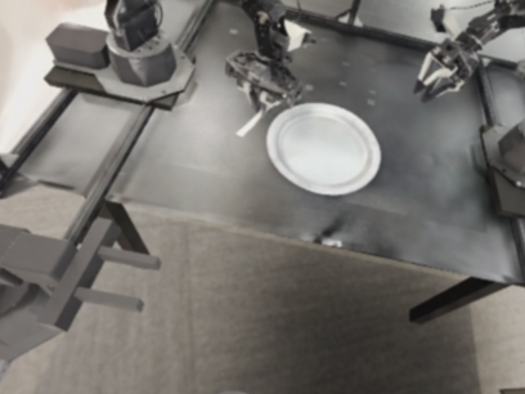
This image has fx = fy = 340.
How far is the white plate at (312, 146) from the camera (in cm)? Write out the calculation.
True size ≈ 26.0 cm
Edges: (269, 130), (378, 166)
Apparent size = sqrt((378 - 269)^2 + (166 - 130)^2) = 115 px
Depth = focal length * true size / apparent size = 340 * 26.0 / 115 = 76.9 cm
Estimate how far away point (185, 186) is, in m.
0.674
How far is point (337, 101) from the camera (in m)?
0.884
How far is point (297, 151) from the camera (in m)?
0.769
